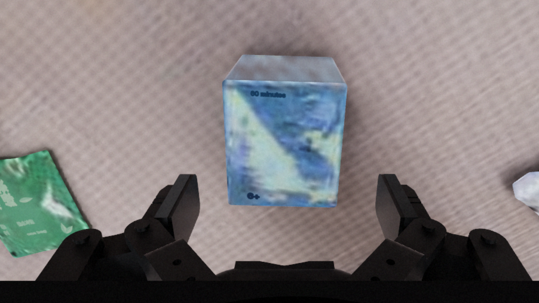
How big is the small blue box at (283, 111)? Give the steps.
True size ≈ 10.5 cm
Endpoints: (281, 206), (285, 55)
Size in the image = √((285 − 281)² + (206 − 55)²) = 151 px
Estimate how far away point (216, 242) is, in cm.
34.4
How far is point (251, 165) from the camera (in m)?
0.22
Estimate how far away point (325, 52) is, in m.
0.27
